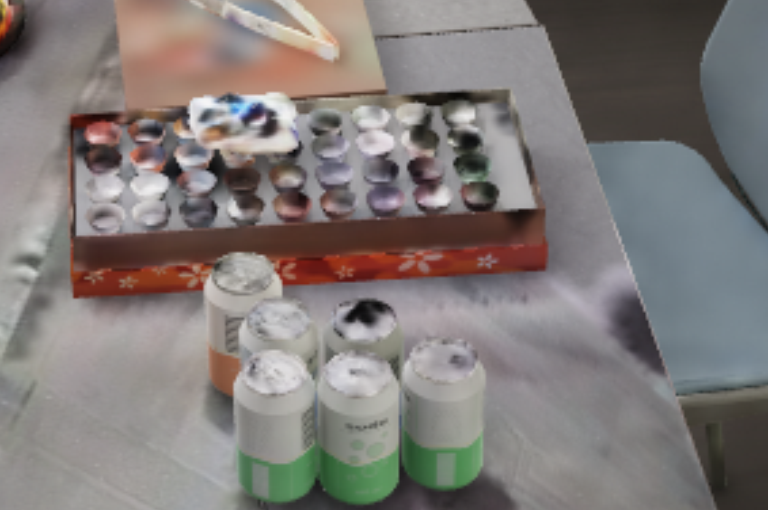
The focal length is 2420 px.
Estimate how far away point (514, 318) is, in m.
2.17
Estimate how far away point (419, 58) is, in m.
2.52
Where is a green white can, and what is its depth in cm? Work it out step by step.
Position in the image: (451, 370)
Endpoints: (443, 336), (443, 491)
Size in the image = 491 - 336 = 155 px
Actual size: about 12.8 cm
Distance = focal length * actual size / size in the image = 2420 * 12.8 / 155 = 199.8 cm
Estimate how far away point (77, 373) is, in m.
2.15
